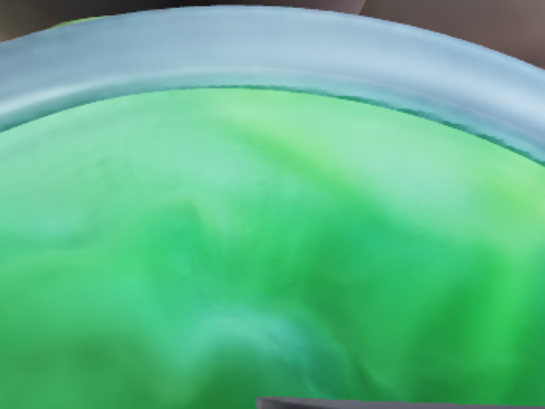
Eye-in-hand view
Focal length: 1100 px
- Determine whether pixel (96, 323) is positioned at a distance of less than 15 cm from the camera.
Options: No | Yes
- No
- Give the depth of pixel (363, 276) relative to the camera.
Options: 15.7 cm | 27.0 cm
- 27.0 cm
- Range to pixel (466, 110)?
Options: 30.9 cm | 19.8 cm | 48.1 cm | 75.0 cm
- 19.8 cm
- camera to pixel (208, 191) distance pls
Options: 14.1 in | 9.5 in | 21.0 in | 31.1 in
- 9.5 in
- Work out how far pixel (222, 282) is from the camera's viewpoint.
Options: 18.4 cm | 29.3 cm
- 29.3 cm
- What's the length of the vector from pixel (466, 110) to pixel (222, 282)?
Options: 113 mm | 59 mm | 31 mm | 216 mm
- 113 mm
